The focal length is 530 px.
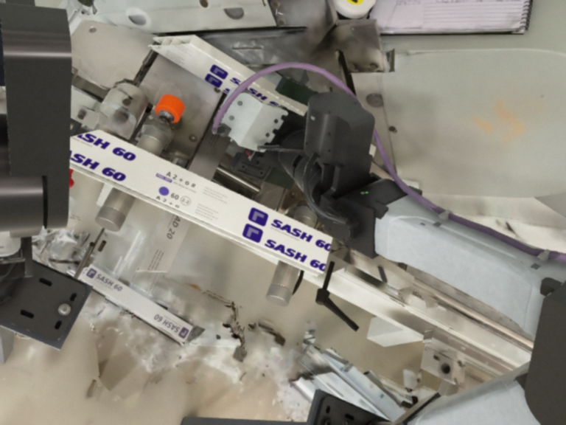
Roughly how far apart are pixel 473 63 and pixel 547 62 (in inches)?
3.39

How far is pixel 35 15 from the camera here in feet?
0.73

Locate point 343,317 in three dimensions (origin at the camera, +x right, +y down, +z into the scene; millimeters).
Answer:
(112, 196, 990)

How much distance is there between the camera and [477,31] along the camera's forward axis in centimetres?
68.0

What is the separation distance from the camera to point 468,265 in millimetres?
463

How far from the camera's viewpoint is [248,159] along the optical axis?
0.68m

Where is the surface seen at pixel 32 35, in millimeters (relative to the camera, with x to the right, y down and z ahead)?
(-103, -73, 219)

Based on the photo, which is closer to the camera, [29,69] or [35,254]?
[29,69]

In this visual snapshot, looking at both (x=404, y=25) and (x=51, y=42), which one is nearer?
(x=51, y=42)

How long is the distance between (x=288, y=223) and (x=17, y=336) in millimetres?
1020

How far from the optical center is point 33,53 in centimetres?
21.9

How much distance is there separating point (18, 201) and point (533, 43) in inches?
24.43

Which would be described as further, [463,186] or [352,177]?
[463,186]

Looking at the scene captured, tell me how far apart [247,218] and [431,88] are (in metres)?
0.32

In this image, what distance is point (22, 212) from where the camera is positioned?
10.42 inches

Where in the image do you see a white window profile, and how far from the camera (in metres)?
(215, 201), 0.690 metres

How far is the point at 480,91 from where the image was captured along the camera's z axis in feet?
2.37

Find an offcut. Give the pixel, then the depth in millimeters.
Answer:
(112, 288), 1529 millimeters

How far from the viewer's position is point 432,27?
2.309 feet
